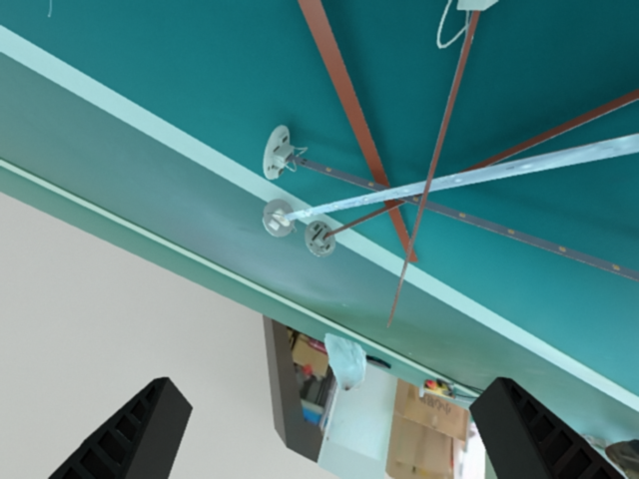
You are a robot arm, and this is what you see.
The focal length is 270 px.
Please tell me the depth of the led strip @ (476, 12) as seen from the camera.
Options: 74 cm | 38 cm | 20 cm | 10 cm
10 cm
how far between the led strip @ (476, 12) and the surface at (556, 421)
Options: 14 cm | 10 cm | 7 cm
14 cm
Find the real distance, not the image one, between the surface at (619, 460) and the surface at (489, 172).
Options: 92 cm | 146 cm
92 cm
How far off is the surface at (619, 460) from whoever took this picture?
Options: 17 cm | 61 cm | 32 cm
61 cm
What's the camera's distance to the surface at (455, 80)?
Options: 6 cm | 3 cm | 1 cm | 12 cm
12 cm
what depth is the surface at (550, 166) at
Options: 22 cm | 39 cm | 13 cm | 67 cm
13 cm
At what distance from the camera does the surface at (489, 172) appear?
Options: 15 cm | 7 cm | 10 cm
15 cm
How far is the surface at (556, 421) from me, looking through this camera?
Options: 4 cm | 2 cm | 8 cm
8 cm
